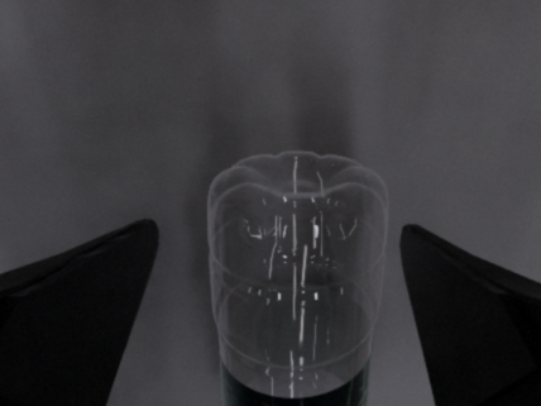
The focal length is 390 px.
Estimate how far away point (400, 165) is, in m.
0.18
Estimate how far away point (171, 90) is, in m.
0.15
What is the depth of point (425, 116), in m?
0.18
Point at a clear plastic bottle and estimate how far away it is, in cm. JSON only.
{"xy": [305, 247], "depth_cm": 11.1}
